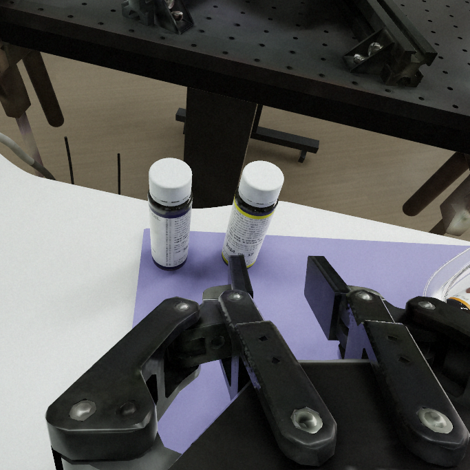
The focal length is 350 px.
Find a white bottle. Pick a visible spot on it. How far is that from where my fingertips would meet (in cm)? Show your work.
Where the fingertips would meet: pixel (274, 274), depth ≈ 17.0 cm
White bottle: pixel (166, 243), depth ≈ 20.4 cm
Ahead = object depth - fingertip depth = 20.4 - 17.0 = 3.4 cm
Right of the fingertips ≈ -5.6 cm
Down from the fingertips ≈ -1.5 cm
Straight-line distance = √(ahead² + right² + down²) = √(3.4² + (-5.6)² + (-1.5)²) = 6.7 cm
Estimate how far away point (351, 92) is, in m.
0.314
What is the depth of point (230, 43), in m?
0.335
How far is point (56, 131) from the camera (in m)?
1.384
